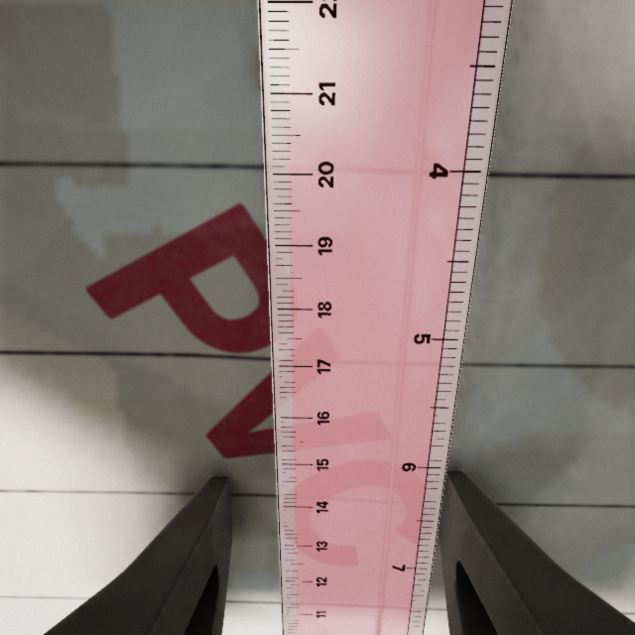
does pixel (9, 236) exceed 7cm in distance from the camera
yes

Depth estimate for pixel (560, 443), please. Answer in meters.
Pixel (560, 443) sits 0.105m from the camera.

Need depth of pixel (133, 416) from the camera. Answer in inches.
Pixel (133, 416) is at a depth of 4.1in.

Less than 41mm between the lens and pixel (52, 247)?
no

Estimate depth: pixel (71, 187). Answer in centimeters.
The z-distance from the camera to pixel (71, 187) is 8.5cm.

